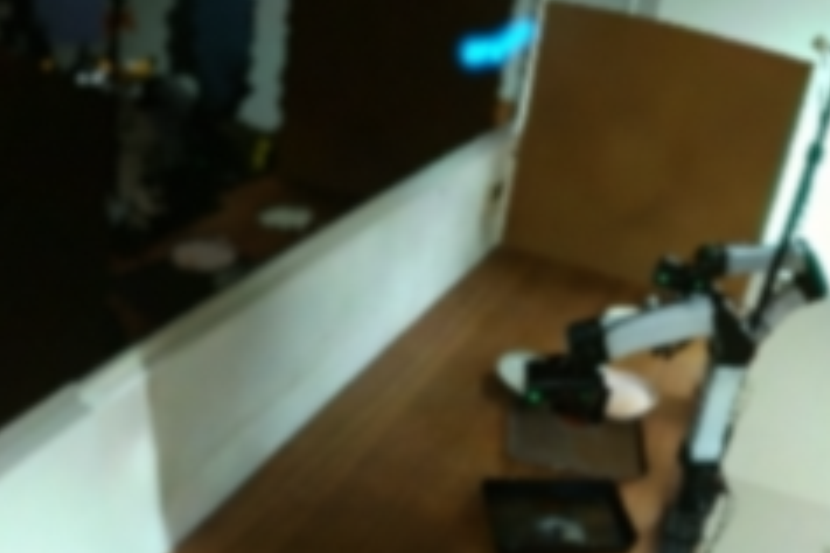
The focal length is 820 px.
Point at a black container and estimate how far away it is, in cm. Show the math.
Location: (572, 523)
Edge pixels: (487, 520), (630, 515)
Apparent size = √((630 - 487)² + (520 - 515)²) = 143 px
Real size ≈ 26.6 cm
Depth = focal length · real size / apparent size = 820 · 26.6 / 143 = 152.5 cm
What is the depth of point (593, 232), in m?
2.47
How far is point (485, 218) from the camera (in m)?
2.32
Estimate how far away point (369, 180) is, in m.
1.63
